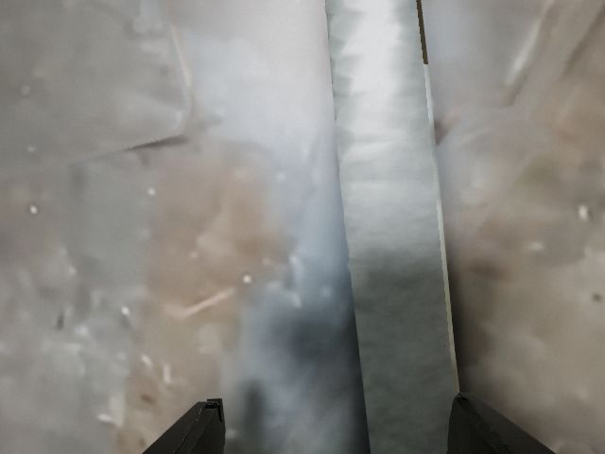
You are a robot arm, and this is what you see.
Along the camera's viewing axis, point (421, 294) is 0.108 m out.
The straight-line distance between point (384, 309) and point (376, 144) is 0.039 m.
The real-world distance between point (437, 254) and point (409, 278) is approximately 0.009 m.
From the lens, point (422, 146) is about 0.104 m away.
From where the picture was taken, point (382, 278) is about 0.108 m away.
